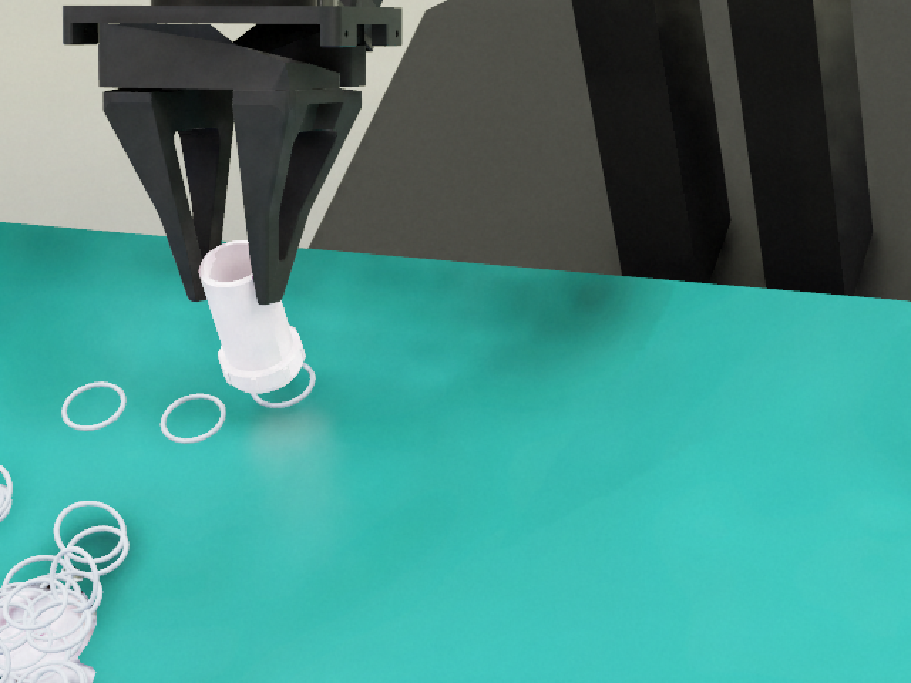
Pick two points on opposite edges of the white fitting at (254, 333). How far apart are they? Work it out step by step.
True size ≈ 5.5 cm
Endpoints: (224, 243), (273, 390)
Size in the image = √((273 - 224)² + (390 - 243)²) = 155 px
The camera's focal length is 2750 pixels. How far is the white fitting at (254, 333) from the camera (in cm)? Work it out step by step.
Depth = focal length × true size / size in the image = 2750 × 5.5 / 155 = 97.6 cm
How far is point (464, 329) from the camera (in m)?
1.001
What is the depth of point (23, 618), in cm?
93.1
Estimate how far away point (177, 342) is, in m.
1.024
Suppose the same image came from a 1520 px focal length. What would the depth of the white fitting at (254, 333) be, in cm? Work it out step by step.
Depth = focal length × true size / size in the image = 1520 × 5.5 / 155 = 53.9 cm
